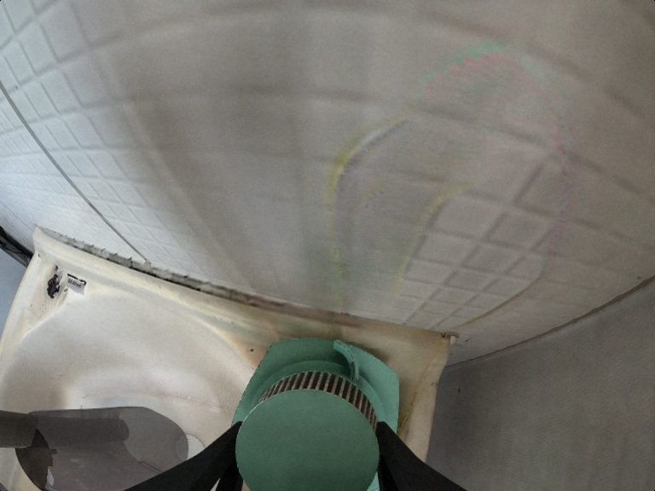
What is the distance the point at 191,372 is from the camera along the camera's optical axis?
1.139 ft

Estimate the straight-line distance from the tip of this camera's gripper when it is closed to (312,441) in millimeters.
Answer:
33

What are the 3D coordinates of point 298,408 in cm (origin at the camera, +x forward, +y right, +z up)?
(8.1, -1.0, -5.3)

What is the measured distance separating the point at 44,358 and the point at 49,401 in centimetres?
7.4

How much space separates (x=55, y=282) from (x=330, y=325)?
1.093 feet

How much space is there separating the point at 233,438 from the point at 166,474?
34mm

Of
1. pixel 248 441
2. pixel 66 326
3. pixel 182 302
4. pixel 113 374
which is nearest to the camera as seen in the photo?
pixel 248 441

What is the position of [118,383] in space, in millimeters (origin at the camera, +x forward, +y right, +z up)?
(314, -322, -213)

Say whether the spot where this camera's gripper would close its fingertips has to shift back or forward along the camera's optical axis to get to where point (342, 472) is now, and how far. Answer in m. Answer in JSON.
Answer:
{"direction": "back", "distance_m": 0.033}

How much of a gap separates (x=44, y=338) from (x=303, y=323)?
0.35 meters

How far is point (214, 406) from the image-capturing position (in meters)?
0.34

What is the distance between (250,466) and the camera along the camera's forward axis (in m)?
0.07

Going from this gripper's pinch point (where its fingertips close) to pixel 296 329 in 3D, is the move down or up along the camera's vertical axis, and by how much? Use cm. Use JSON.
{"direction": "up", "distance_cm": 2.4}

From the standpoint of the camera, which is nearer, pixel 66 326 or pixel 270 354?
pixel 270 354

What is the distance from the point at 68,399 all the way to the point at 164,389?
0.16m

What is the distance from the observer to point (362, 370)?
170mm

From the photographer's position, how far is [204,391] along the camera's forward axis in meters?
0.34

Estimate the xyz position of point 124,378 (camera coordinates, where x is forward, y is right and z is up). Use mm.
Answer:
(319, -311, -205)

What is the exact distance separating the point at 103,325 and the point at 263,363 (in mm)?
255

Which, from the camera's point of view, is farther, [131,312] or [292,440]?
[131,312]

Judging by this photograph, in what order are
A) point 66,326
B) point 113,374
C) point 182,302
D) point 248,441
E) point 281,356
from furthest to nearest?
point 113,374 > point 66,326 > point 182,302 > point 281,356 > point 248,441

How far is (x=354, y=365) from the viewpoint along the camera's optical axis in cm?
14.6

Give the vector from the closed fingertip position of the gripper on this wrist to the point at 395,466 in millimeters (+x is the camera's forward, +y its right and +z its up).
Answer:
(-34, 29, 11)

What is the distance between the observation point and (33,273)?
227mm

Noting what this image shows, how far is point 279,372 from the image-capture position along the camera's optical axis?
0.526 ft

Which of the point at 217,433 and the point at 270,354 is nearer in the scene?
the point at 270,354

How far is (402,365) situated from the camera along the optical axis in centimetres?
18.6
